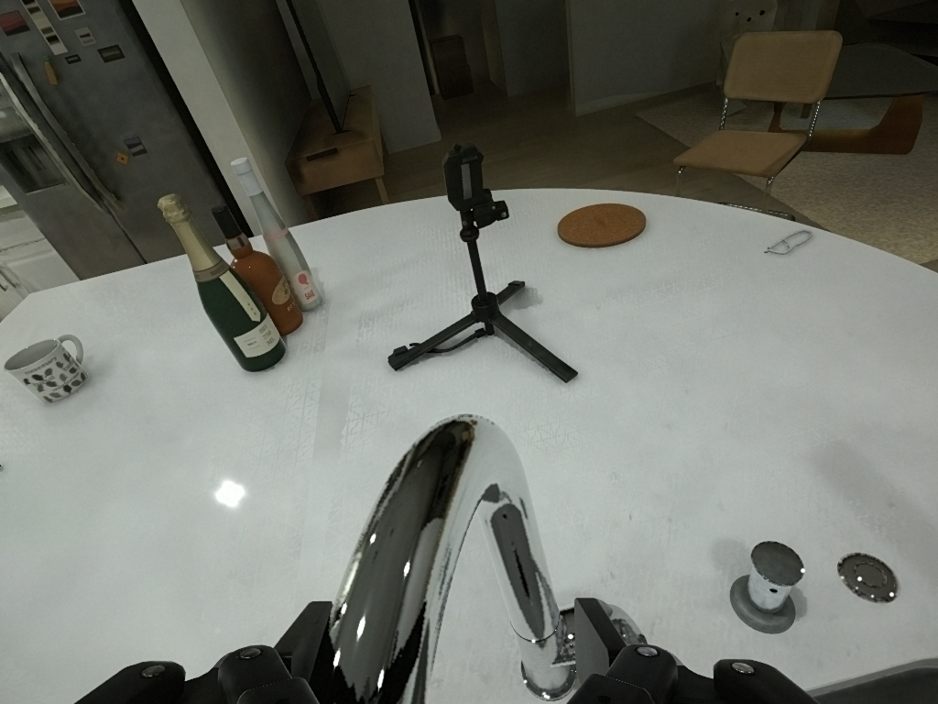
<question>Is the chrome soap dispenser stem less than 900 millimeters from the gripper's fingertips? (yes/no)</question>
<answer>Yes</answer>
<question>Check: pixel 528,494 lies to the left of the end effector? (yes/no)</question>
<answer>No</answer>
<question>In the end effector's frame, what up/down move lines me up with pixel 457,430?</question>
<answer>60 millimeters up</answer>
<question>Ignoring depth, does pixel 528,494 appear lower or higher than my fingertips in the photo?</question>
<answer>Higher</answer>
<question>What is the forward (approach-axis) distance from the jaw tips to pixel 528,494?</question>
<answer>Around 119 millimeters</answer>
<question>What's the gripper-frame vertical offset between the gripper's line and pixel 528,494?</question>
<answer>21 millimeters up</answer>
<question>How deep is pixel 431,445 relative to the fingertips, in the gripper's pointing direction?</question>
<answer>Around 8 millimeters</answer>
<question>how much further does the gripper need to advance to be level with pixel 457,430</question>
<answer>Around 23 millimeters</answer>
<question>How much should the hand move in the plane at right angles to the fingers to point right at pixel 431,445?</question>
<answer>9 millimeters left, then 55 millimeters up</answer>
